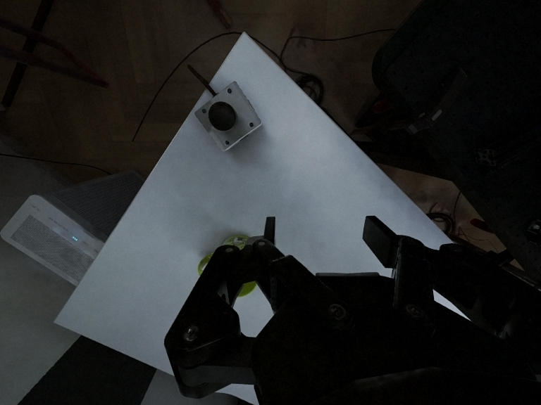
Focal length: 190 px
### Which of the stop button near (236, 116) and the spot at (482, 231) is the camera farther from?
The spot at (482, 231)

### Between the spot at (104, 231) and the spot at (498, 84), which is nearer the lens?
The spot at (498, 84)

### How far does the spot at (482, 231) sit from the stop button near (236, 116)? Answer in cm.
179.6 cm

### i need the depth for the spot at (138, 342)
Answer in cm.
52.8 cm

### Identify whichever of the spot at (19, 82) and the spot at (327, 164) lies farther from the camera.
The spot at (19, 82)

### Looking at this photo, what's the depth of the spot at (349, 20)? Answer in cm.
89.6 cm

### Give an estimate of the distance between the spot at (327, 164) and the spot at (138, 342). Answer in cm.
67.3 cm

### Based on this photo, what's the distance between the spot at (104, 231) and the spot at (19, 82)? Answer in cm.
93.8 cm

